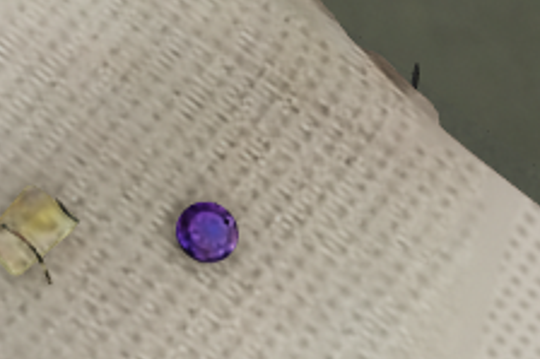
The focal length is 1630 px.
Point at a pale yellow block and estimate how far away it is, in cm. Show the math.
Position in the image: (10, 232)
Opposite edges: (11, 274), (50, 196)
Span in the image = sqrt((50 - 11)^2 + (274 - 196)^2) = 87 px
Actual span: about 3.9 cm
Depth = focal length * actual span / span in the image = 1630 * 3.9 / 87 = 73.1 cm
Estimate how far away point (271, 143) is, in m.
0.742
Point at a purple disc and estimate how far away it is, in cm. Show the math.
Position in the image: (201, 227)
Opposite edges: (175, 232), (238, 232)
Span in the image = 238 - 175 = 63 px
Actual span: about 2.8 cm
Depth = focal length * actual span / span in the image = 1630 * 2.8 / 63 = 72.4 cm
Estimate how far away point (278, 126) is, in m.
0.746
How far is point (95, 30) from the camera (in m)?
0.751
